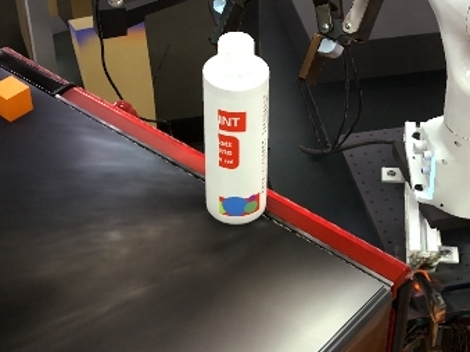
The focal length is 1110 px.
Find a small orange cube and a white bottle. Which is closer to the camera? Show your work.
Small orange cube: pixel (18, 99), depth ≈ 98.7 cm
White bottle: pixel (232, 137), depth ≈ 84.7 cm
Comparison: 84.7 < 98.7
Answer: white bottle
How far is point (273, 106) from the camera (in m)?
2.062
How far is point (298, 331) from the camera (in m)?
0.832
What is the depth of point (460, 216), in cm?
172.7
